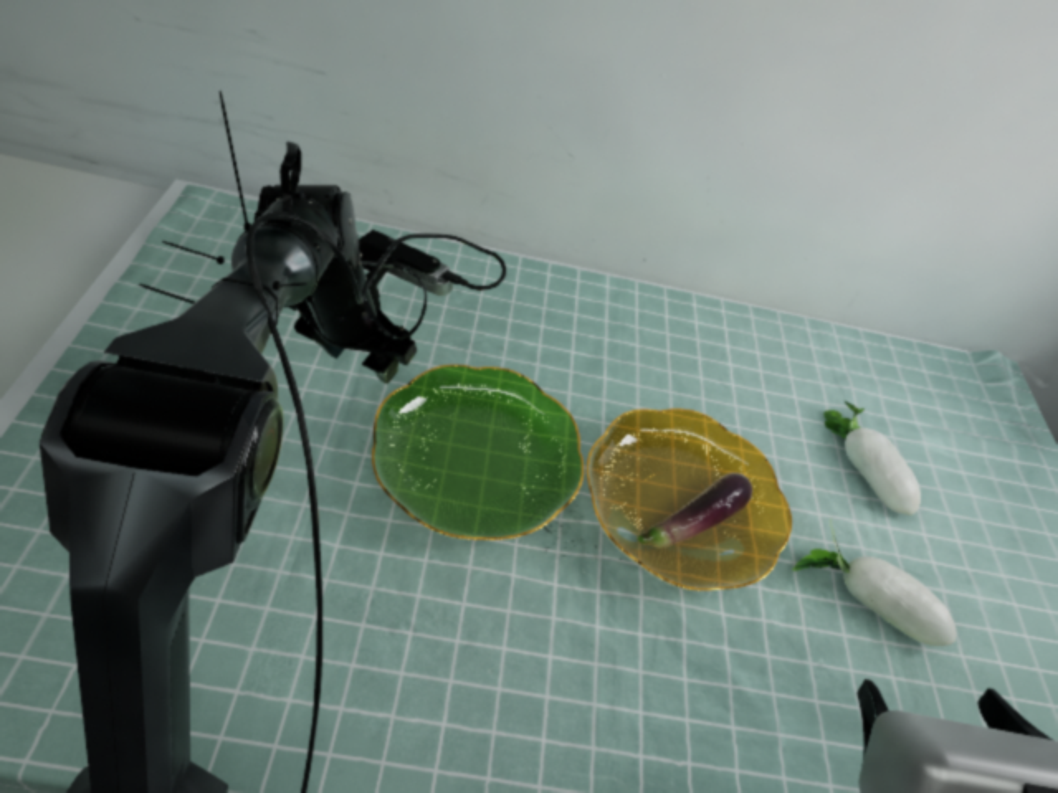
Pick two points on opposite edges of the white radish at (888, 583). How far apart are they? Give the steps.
True size ≈ 5.7 cm
Edge pixels: (870, 609), (899, 568)
Size in pixels = √((899 - 870)² + (609 - 568)²) = 50 px
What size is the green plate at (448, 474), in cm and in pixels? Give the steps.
True size ≈ 24.5 cm
Edge pixels: (372, 452), (581, 452)
Size in pixels = 581 - 372 = 209 px
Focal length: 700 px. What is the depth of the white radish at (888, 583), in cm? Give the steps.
Distance from the camera = focal length × true size / size in pixels = 700 × 5.7 / 50 = 79.8 cm
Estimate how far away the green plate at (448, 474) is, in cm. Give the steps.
Distance from the camera = focal length × true size / size in pixels = 700 × 24.5 / 209 = 82.1 cm
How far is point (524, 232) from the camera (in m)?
1.087
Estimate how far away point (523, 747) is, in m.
0.647
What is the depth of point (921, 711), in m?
0.741
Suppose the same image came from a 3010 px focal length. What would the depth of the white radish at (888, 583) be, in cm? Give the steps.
Distance from the camera = focal length × true size / size in pixels = 3010 × 5.7 / 50 = 343.1 cm
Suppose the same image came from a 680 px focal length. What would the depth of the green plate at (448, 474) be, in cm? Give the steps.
Distance from the camera = focal length × true size / size in pixels = 680 × 24.5 / 209 = 79.7 cm
